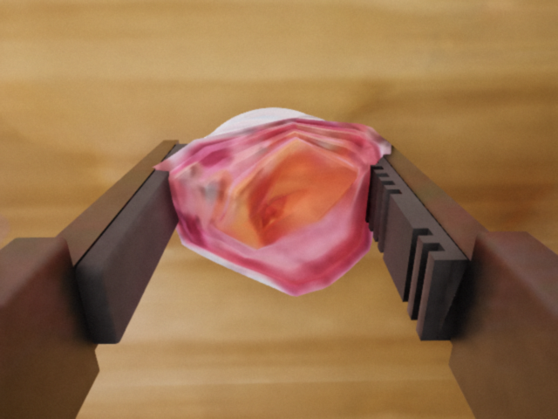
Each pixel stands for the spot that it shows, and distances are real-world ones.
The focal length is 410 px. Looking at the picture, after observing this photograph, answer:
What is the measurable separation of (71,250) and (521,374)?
0.050 m

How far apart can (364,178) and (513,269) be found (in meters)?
0.042

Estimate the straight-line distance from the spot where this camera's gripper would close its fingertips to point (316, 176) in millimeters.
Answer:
28

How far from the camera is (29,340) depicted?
0.038 meters

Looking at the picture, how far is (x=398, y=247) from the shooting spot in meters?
0.061

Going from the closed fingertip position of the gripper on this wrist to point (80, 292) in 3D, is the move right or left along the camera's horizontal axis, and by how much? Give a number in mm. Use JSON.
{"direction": "left", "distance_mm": 22}

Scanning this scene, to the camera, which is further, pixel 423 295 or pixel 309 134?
pixel 309 134

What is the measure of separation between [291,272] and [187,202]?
0.025 metres

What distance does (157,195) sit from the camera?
68 mm

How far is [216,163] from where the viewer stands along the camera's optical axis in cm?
7.1

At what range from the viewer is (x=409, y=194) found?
0.213 feet

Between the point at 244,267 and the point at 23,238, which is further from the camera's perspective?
the point at 244,267

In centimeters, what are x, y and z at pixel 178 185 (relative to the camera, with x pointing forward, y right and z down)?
(7.4, -1.8, -0.4)

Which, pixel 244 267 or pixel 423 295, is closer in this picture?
pixel 423 295

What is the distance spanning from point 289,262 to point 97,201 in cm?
3.6

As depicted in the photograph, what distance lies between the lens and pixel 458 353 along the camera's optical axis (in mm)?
50

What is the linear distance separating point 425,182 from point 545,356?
0.131ft

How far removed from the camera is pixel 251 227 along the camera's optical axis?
7.2 cm

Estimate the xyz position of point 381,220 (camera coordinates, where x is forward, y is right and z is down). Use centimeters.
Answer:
(7.1, 1.8, 0.2)

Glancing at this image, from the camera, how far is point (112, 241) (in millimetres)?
52

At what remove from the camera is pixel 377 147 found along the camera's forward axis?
8.2 cm

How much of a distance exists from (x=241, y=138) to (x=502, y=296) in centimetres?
4.8

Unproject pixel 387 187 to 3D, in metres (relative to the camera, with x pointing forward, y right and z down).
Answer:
(0.068, 0.018, -0.004)

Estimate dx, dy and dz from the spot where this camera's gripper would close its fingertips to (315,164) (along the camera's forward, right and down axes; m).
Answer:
(-0.028, 0.007, 0.003)
